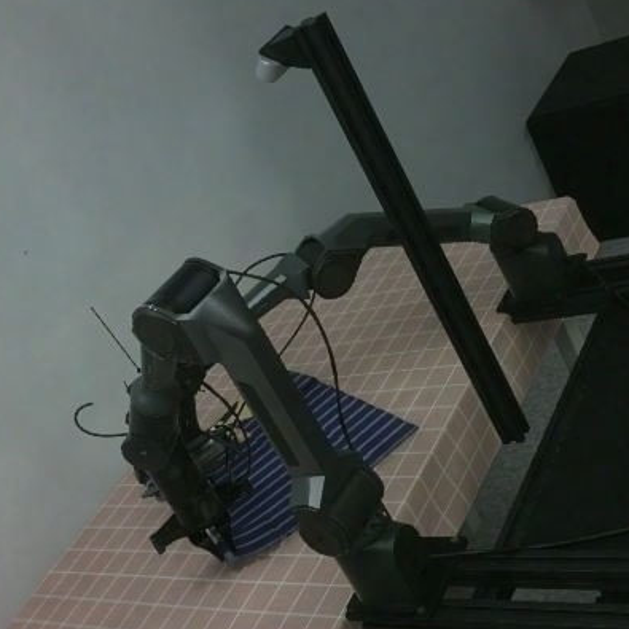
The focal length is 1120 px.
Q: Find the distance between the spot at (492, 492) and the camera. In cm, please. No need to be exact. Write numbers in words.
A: two hundred fifty-seven centimetres
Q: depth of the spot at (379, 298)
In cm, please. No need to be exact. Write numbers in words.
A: one hundred ninety-three centimetres
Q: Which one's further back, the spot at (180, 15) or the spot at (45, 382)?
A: the spot at (180, 15)
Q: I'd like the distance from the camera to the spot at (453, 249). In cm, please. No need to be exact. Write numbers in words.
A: one hundred ninety-five centimetres
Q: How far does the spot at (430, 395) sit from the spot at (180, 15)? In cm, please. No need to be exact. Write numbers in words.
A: ninety-five centimetres
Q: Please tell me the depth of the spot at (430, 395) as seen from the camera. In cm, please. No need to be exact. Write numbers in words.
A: one hundred fifty-nine centimetres
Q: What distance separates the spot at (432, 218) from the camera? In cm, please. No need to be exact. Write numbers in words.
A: one hundred fifty-seven centimetres
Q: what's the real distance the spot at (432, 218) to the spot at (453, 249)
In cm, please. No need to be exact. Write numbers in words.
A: thirty-nine centimetres
